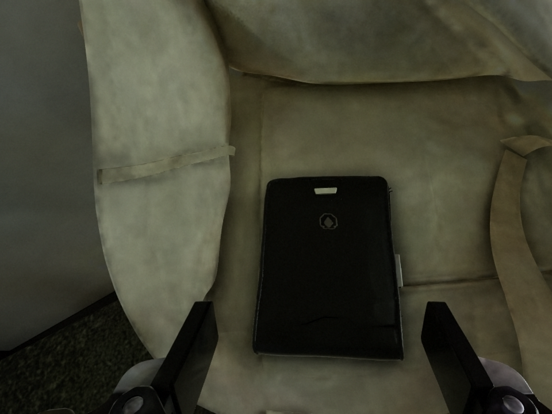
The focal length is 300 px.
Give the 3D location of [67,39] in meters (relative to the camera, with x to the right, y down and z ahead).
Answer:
(-0.256, -0.208, 0.413)

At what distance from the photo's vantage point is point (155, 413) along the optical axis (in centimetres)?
8.1

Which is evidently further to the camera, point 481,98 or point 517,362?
point 481,98

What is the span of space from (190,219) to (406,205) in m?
0.144

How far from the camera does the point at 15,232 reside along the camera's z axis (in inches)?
24.22

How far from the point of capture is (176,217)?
0.589 feet

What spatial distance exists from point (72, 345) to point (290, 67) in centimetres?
58.8

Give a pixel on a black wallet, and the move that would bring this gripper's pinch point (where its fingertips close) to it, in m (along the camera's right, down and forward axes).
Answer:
(322, 306), offset (0.007, 0.013, 0.028)

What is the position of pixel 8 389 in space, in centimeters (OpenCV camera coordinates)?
(-42.8, 29.6, 54.8)

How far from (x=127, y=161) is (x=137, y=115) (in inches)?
0.97

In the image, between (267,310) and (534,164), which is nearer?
(267,310)

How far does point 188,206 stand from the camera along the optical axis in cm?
18.8

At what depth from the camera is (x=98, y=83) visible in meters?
0.139

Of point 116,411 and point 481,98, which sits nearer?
point 116,411

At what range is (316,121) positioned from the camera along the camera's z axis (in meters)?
0.253

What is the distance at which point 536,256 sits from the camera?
0.590ft

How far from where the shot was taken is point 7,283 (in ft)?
2.340

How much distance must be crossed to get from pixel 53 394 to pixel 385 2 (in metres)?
0.697
